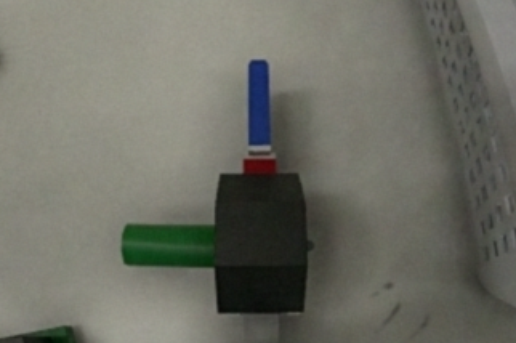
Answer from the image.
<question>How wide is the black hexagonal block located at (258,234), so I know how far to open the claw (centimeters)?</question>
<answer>2.8cm</answer>
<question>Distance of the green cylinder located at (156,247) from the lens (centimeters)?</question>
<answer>15.2cm</answer>
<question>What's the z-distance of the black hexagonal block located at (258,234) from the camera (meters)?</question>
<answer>0.136m</answer>
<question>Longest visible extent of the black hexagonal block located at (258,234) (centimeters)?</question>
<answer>4.7cm</answer>
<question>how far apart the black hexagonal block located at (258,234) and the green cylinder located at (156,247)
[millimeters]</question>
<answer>39mm</answer>
